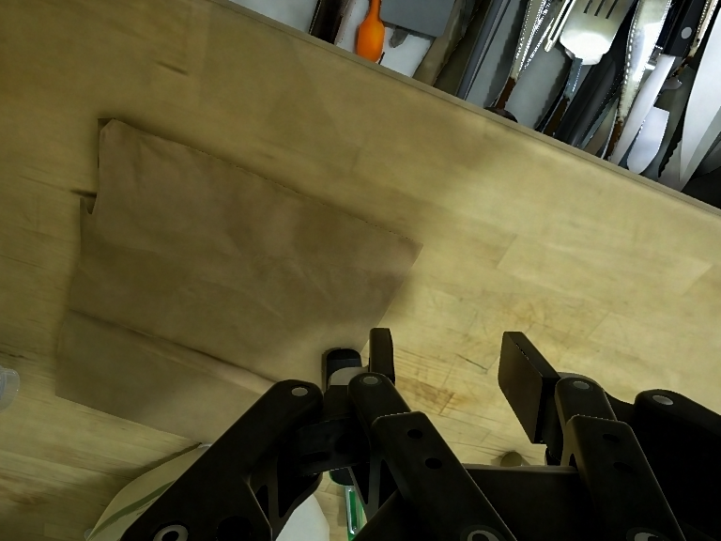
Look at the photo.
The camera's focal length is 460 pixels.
fingertip-to-brown paper near [162, 250] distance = 6.3 inches.
the fork near [581, 27] camera depth = 13.4 inches.
sideways offset of the metal cutlery near [646, 33] from fingertips = 6.9 inches to the right.
gripper-frame up/down to the long metal utensil near [538, 6] = 6.6 inches up.
